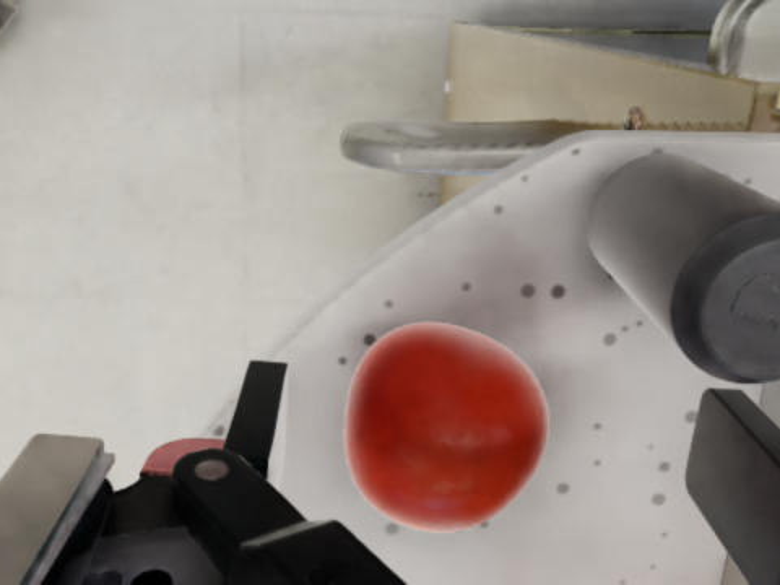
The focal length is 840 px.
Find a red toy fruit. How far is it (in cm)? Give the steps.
Pixel: (459, 426)
Opposite edges: (410, 527), (476, 331)
Size in pixels = sqrt((476 - 410)^2 + (527 - 331)^2) = 207 px
True size: about 4.1 cm
Depth = focal length * true size / size in pixels = 840 * 4.1 / 207 = 16.6 cm
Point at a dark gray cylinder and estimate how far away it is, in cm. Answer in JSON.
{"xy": [722, 241], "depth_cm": 12.3}
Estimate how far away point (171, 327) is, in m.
0.793
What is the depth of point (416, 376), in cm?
15.7
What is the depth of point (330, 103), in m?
0.719
